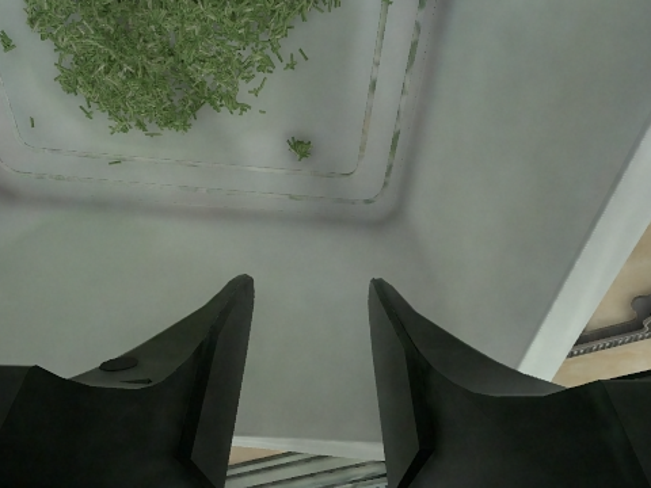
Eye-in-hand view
To be level with the spot at pixel (98, 29), the gripper must still advance 137 millimeters.
Distance from the claw tips to the spot at pixel (29, 118) is estimated at 209 millimeters.
The spot at pixel (98, 29) lies to the gripper's left.
